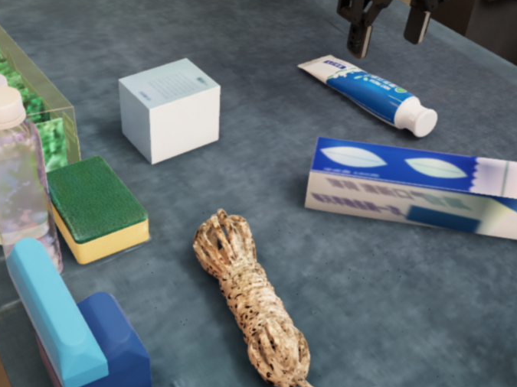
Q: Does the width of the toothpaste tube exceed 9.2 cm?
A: nope
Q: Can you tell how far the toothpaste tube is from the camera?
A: approximately 75.4 cm
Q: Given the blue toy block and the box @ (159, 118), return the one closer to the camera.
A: the blue toy block
